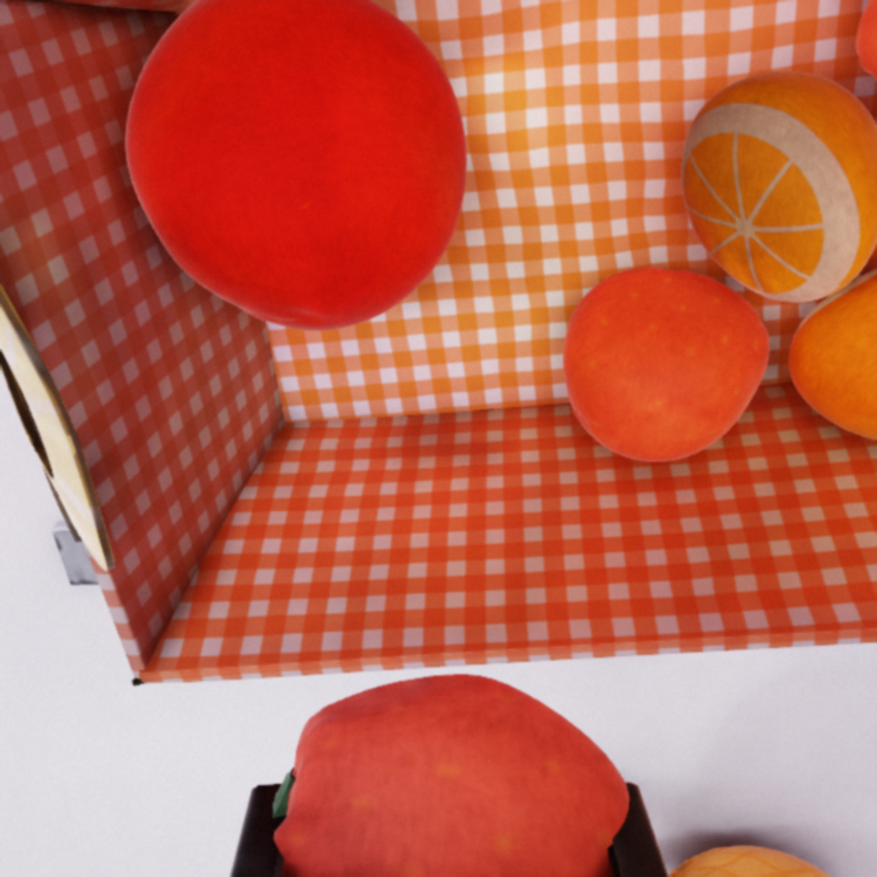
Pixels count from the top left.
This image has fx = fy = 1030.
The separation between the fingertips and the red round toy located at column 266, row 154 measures 13 cm.
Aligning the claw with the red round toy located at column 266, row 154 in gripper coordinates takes 4 cm to the left and 10 cm up.
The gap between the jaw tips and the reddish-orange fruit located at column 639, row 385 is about 14 cm.
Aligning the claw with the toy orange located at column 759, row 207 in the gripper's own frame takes 7 cm to the right and 9 cm up.
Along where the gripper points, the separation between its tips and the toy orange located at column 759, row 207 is 11 cm.
